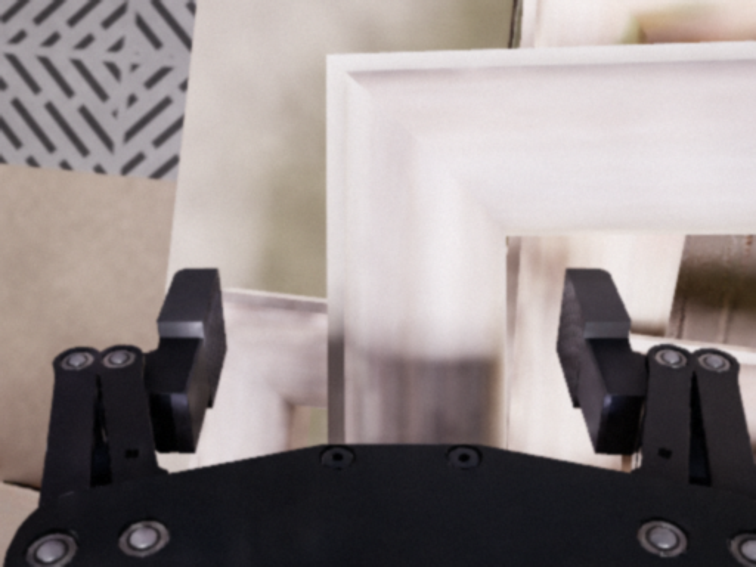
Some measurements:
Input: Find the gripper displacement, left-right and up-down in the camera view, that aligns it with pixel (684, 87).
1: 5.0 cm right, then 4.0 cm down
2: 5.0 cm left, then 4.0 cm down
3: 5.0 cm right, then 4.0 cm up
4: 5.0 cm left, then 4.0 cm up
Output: 3
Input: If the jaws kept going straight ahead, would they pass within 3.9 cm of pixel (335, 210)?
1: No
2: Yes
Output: 2
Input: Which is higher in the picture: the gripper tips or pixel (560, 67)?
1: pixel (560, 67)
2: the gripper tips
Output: 1
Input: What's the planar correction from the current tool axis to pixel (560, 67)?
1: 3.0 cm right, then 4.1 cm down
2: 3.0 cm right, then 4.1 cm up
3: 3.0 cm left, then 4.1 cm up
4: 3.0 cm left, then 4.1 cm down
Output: 2
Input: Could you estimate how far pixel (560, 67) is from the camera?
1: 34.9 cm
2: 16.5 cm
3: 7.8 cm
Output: 2
